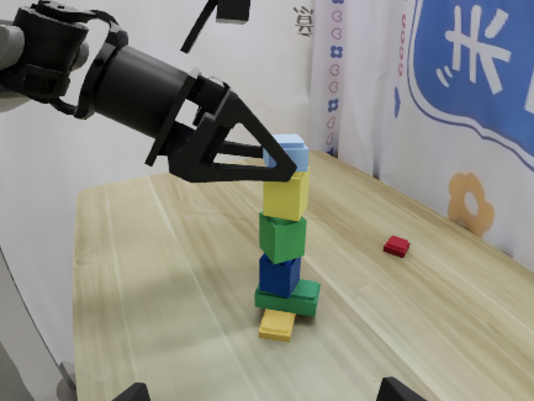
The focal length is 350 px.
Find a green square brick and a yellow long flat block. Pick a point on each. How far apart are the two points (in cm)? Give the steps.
Green square brick: pixel (287, 239), depth ≈ 30.7 cm
Yellow long flat block: pixel (276, 323), depth ≈ 34.1 cm
Difference across the image ≈ 8.4 cm
Depth difference = 34.1 − 30.7 = 3.4 cm
Straight-line distance = √(difference across the image² + depth difference²) = √(8.4² + 3.4²) = 9.1 cm
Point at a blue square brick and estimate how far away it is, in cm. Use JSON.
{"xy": [275, 279], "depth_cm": 33.4}
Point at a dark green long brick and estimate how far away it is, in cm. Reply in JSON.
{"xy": [307, 296], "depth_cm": 34.1}
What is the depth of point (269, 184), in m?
0.286
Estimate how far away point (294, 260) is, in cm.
32.7
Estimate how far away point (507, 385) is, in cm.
26.5
